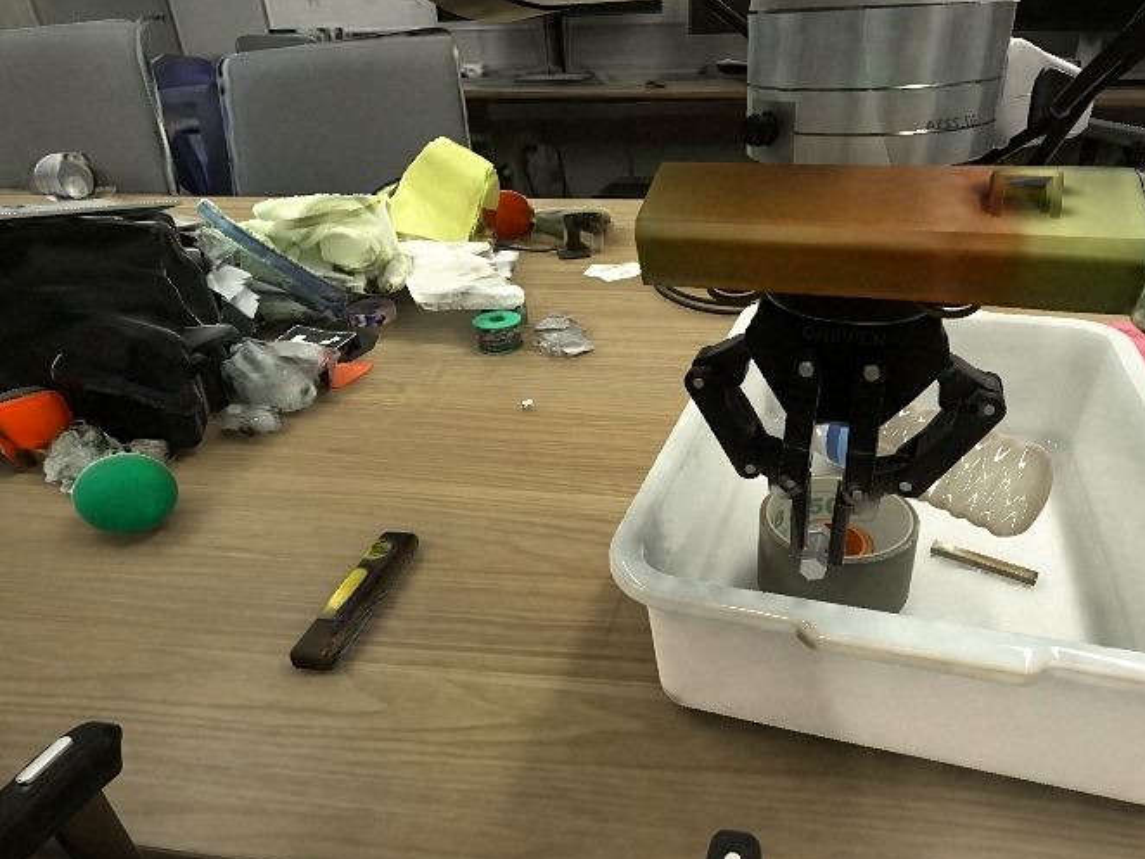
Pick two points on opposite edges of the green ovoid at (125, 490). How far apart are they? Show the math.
True size ≈ 5.7 cm
Opposite edges: (125, 452), (125, 534)
Size in pixels = 534 - 452 = 82 px
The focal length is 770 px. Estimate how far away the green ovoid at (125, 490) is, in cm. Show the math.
Depth = focal length × true size / size in pixels = 770 × 5.7 / 82 = 53.5 cm
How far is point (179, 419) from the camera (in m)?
0.593
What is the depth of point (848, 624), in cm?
29.1
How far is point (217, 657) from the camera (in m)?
0.418
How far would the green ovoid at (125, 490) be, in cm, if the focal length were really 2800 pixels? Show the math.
Depth = focal length × true size / size in pixels = 2800 × 5.7 / 82 = 194.6 cm
